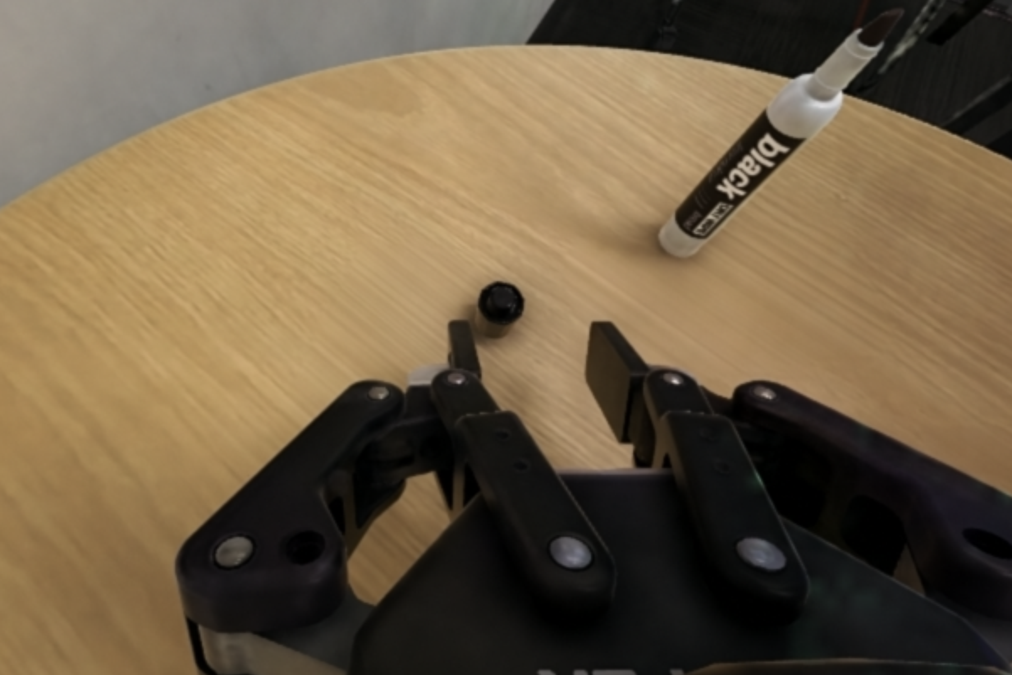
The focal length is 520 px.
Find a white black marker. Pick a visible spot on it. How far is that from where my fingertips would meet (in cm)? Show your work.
Where the fingertips would meet: at (530, 346), depth ≈ 17.1 cm
White black marker: at (768, 157), depth ≈ 17.1 cm
Ahead = object depth - fingertip depth = 17.1 - 17.1 = 0.0 cm
Right of the fingertips ≈ 7.9 cm
Down from the fingertips ≈ -6.2 cm
Straight-line distance = √(ahead² + right² + down²) = √(0.0² + 7.9² + (-6.2)²) = 10.0 cm
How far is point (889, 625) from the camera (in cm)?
6.7
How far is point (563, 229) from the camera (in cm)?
24.1
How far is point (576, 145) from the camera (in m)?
0.259
